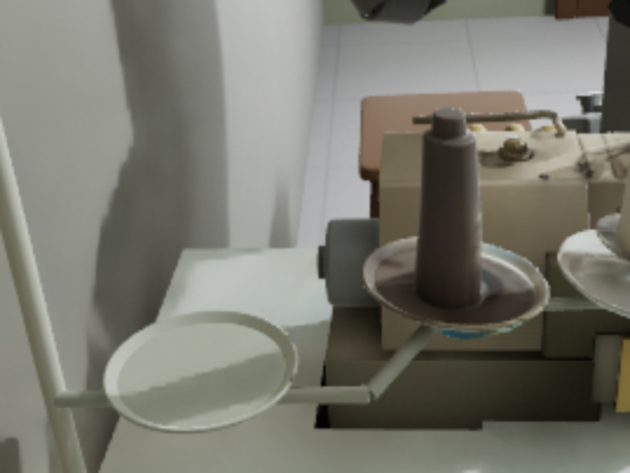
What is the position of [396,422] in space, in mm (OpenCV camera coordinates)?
(67, 152, 877)

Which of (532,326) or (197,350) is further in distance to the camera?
(532,326)

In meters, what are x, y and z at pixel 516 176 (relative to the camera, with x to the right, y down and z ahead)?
(0.150, -0.044, 0.807)

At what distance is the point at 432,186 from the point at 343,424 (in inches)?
12.94

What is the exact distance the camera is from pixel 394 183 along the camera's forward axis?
32.03 inches

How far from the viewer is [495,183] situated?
0.805 metres

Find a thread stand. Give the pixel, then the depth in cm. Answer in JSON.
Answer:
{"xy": [228, 378], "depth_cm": 64.0}

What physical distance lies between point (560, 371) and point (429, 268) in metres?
0.247

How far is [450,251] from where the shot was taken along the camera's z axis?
62.7 centimetres

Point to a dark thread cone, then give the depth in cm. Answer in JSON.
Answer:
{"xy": [448, 211], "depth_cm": 61.6}

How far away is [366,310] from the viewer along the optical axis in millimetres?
905

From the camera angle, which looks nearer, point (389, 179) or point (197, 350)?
point (197, 350)

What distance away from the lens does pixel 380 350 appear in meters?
0.857

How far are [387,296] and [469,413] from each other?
248 millimetres

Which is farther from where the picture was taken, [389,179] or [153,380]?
[389,179]

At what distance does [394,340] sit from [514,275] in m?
0.181

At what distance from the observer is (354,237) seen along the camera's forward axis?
0.860 meters

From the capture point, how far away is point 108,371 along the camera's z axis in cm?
64.8

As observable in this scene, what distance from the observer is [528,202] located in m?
0.803
